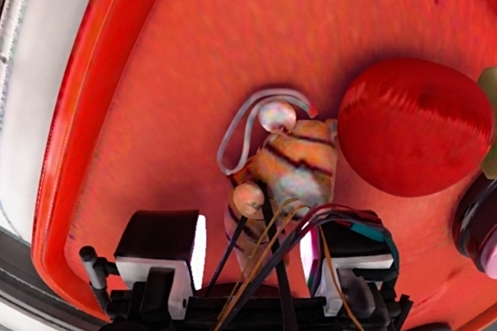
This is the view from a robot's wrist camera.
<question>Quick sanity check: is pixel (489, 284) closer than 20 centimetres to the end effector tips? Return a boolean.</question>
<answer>False</answer>
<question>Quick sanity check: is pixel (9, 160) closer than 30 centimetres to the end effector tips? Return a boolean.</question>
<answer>True</answer>
